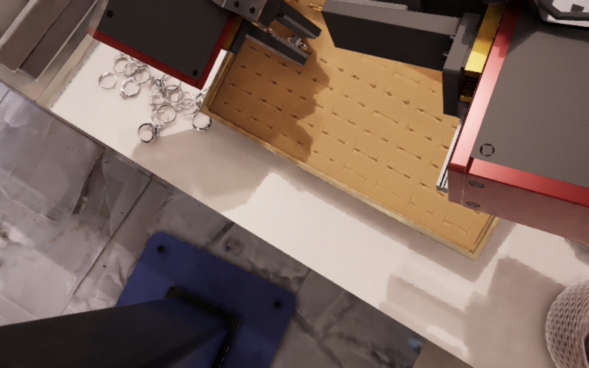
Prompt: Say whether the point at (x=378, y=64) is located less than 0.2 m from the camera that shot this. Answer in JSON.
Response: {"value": false}

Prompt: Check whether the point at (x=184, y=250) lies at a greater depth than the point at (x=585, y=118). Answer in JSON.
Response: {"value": true}

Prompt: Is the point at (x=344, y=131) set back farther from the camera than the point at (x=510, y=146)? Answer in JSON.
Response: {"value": true}

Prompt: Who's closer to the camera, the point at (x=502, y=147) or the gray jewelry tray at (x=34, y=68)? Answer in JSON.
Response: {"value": "point at (x=502, y=147)"}

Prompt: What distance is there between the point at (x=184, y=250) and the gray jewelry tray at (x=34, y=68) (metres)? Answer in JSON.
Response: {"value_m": 0.76}

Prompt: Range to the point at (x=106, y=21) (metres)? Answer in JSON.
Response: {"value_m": 0.29}

